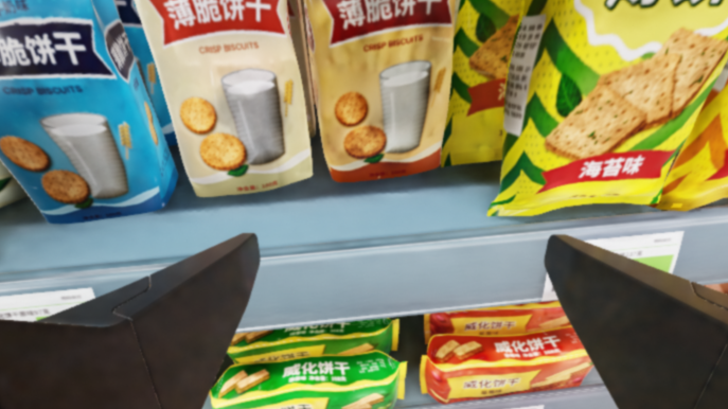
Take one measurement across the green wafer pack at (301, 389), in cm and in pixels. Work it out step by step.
Actual size ≈ 18.2 cm
Edges: (211, 400), (404, 378)
Size in pixels = √((404 − 211)² + (400 − 378)²) = 194 px
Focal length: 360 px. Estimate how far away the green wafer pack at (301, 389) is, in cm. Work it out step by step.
Depth = focal length × actual size ÷ size in pixels = 360 × 18.2 ÷ 194 = 33.8 cm
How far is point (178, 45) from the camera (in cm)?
20.3
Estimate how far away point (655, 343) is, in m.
0.07
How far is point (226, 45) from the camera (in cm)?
20.4
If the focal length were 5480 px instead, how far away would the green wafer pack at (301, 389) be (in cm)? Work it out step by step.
Depth = focal length × actual size ÷ size in pixels = 5480 × 18.2 ÷ 194 = 514.1 cm
